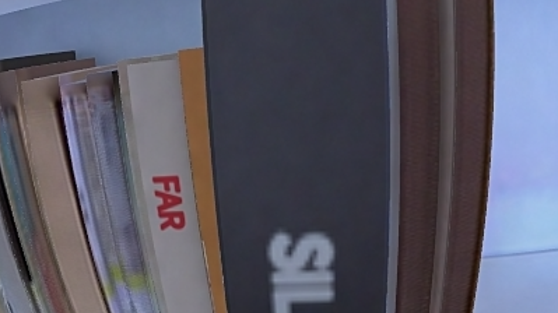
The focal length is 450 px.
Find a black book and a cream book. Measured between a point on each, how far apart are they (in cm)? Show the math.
Black book: at (330, 17), depth ≈ 6.0 cm
Cream book: at (183, 289), depth ≈ 23.4 cm
Gap in the image plane ≈ 10.7 cm
Depth gap = 23.4 - 6.0 = 17.4 cm
Distance = √(gap in the image plane² + depth gap²) = √(10.7² + 17.4²) = 20.4 cm
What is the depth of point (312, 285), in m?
0.070
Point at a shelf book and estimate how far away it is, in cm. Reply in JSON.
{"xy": [122, 176], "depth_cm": 25.9}
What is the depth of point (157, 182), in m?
0.216
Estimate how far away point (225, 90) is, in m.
0.063
